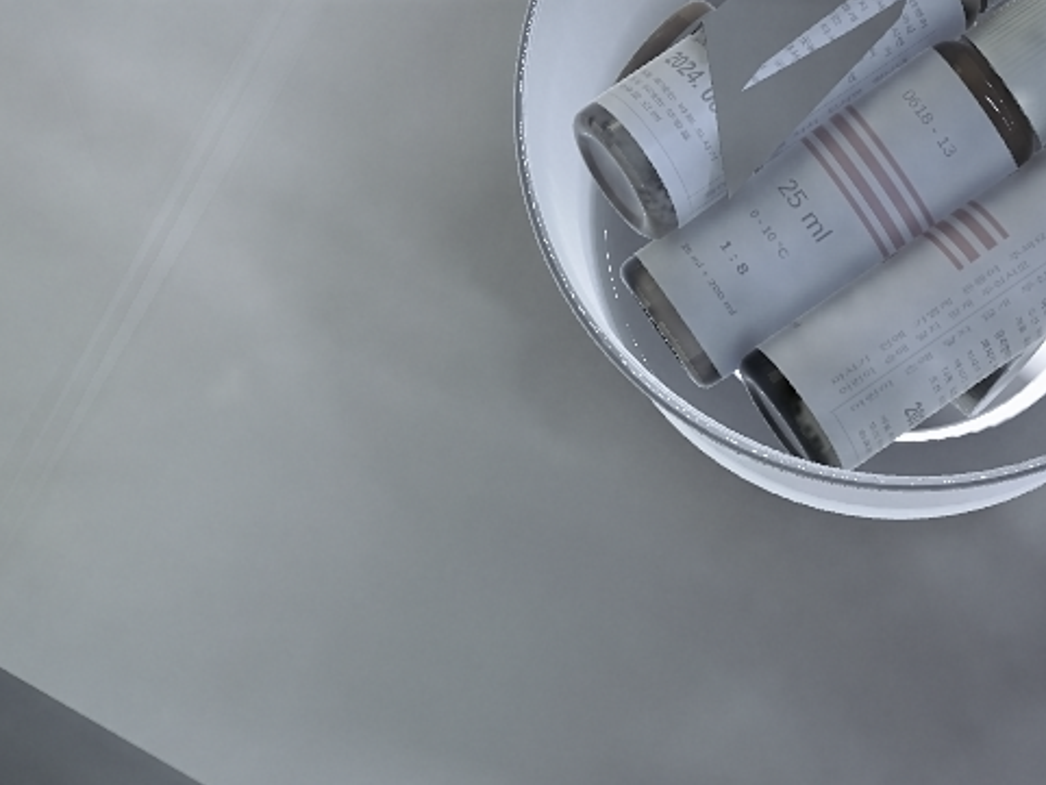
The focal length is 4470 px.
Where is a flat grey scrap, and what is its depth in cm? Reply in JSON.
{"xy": [749, 122], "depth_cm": 67.8}
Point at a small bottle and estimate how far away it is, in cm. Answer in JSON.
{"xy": [968, 140], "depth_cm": 67.7}
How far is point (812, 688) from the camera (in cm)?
71.3
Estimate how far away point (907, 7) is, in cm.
68.4
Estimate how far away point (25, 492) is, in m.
0.73
